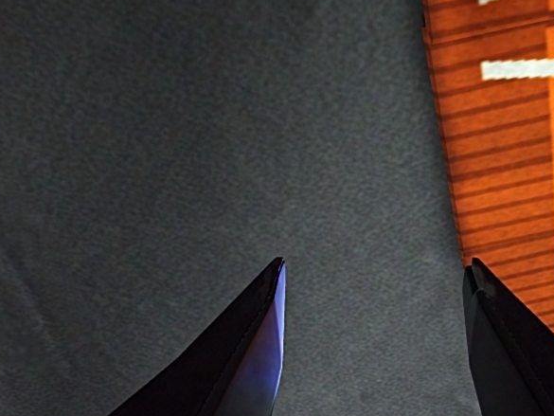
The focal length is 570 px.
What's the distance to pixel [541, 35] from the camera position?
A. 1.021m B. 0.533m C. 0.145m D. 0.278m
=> C. 0.145m
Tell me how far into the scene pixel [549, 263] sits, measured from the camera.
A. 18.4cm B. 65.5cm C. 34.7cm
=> A. 18.4cm
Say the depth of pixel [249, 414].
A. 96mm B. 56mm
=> A. 96mm
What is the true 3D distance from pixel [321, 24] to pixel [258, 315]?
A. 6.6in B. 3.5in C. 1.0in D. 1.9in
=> B. 3.5in
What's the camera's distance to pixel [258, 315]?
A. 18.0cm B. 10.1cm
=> B. 10.1cm
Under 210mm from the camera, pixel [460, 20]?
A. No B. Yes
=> B. Yes
